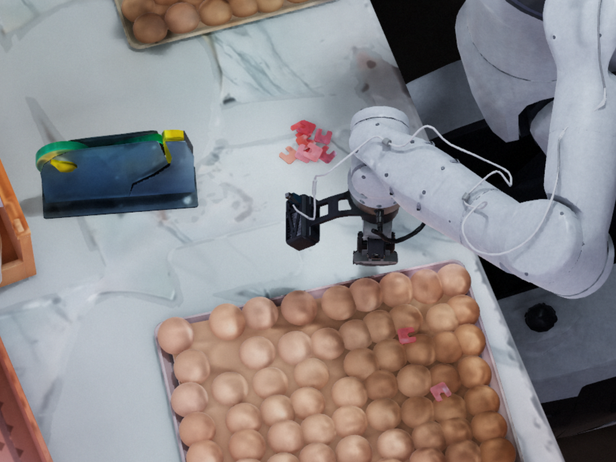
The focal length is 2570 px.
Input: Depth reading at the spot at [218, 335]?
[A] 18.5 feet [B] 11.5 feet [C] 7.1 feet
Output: [B] 11.5 feet
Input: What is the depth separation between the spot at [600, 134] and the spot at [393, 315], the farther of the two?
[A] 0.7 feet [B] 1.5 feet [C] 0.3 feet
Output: [B] 1.5 feet
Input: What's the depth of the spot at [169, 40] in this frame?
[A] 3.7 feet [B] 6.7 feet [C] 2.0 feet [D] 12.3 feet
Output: [D] 12.3 feet
